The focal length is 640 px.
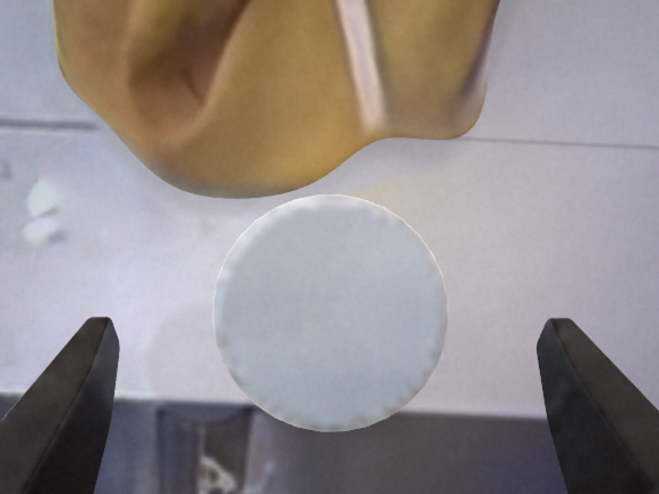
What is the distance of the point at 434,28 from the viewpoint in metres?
0.35

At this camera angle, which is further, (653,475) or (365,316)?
(365,316)

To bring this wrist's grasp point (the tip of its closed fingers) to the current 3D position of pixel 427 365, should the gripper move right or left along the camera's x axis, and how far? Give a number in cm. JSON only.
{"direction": "right", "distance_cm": 2.3}

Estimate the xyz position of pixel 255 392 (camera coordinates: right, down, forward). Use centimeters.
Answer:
(-1.7, 3.4, 15.0)

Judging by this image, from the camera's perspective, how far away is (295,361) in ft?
0.50

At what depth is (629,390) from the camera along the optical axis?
4.35 inches

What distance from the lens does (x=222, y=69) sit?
1.190ft

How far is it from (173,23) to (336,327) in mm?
239

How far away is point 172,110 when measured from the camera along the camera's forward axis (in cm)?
35.1

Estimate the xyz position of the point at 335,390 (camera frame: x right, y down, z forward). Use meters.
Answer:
(0.001, 0.034, 0.151)

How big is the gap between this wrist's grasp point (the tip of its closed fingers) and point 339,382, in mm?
26

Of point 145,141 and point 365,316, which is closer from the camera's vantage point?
point 365,316

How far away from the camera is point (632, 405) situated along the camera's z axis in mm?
108

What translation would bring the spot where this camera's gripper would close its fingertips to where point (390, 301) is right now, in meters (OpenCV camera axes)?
(0.015, -0.004, 0.025)

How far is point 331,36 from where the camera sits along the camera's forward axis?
0.37 metres

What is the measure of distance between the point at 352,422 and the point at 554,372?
0.05 meters

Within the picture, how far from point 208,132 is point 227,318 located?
0.23 meters

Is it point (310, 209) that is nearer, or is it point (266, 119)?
point (310, 209)

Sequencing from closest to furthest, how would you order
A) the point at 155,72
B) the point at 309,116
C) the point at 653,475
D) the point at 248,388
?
the point at 653,475, the point at 248,388, the point at 155,72, the point at 309,116

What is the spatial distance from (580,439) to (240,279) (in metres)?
0.08

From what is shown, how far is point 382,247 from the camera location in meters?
0.16

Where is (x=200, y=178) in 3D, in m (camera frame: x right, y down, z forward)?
(-0.074, -0.039, 0.364)

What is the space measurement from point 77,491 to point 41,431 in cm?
1.7

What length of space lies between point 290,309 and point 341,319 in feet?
0.04

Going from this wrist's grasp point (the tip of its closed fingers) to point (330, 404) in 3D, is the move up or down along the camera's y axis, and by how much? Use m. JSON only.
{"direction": "down", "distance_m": 0.020}

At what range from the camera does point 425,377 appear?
6.02 inches

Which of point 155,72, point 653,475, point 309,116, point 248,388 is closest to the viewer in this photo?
point 653,475
